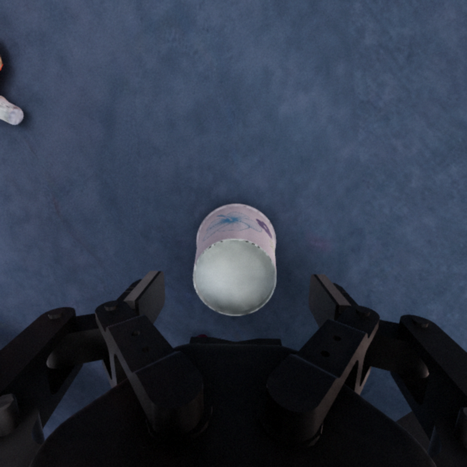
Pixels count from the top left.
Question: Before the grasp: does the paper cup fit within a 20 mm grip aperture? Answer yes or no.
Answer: No

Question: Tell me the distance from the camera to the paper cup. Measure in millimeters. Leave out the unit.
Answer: 154

